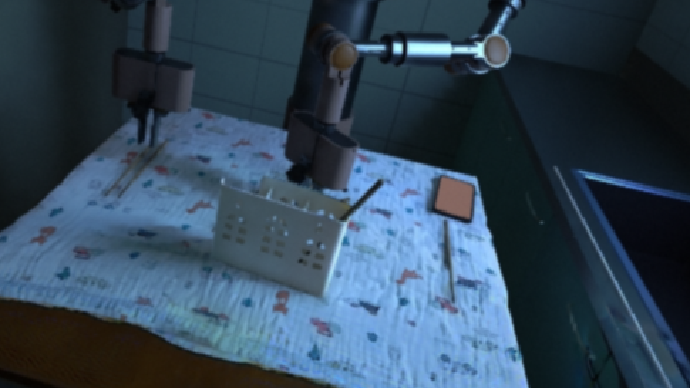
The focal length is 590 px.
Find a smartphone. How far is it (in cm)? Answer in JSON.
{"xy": [454, 202], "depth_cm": 120.4}
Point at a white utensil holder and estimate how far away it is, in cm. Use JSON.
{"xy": [229, 240], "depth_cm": 90.2}
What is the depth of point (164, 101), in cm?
104.1
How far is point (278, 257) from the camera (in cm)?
88.7
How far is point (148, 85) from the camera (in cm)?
103.4
